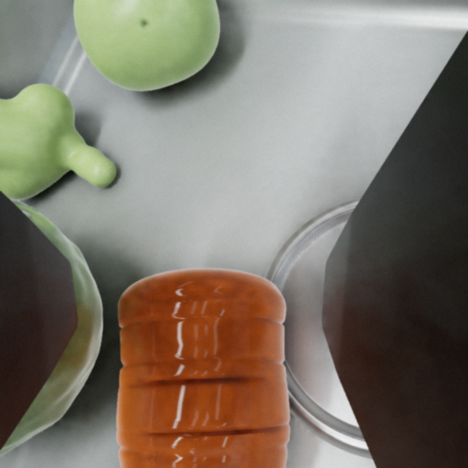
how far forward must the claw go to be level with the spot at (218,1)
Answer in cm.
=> 8.3 cm along the approach axis.
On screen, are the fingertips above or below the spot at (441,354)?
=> The fingertips appear above the spot at (441,354) in the shot.
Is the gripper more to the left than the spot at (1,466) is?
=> No.
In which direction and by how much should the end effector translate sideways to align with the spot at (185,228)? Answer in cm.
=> About 0.6 cm left.
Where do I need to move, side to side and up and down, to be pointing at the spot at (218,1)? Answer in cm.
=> Correction is 0.1 cm right and 5.0 cm up.
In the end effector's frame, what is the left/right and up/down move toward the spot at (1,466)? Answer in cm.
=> Move 4.8 cm left and 5.3 cm down.
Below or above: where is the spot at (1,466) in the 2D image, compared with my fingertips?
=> The spot at (1,466) appears below the fingertips in the 2D image.
